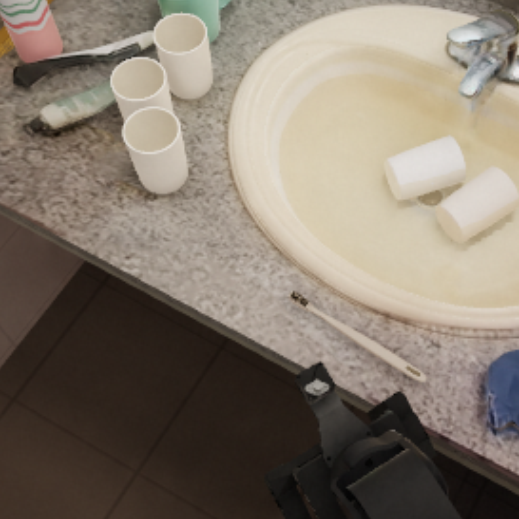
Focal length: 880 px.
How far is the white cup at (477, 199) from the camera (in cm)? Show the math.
Actual size: about 9.4 cm
Endpoints: (450, 218), (509, 178)
Size in pixels = sqrt((509 - 450)^2 + (218 - 178)^2) = 71 px
Depth = focal length * actual size / size in pixels = 880 * 9.4 / 71 = 116.5 cm
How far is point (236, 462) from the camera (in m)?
1.726
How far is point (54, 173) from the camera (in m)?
1.077
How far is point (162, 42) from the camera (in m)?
1.097
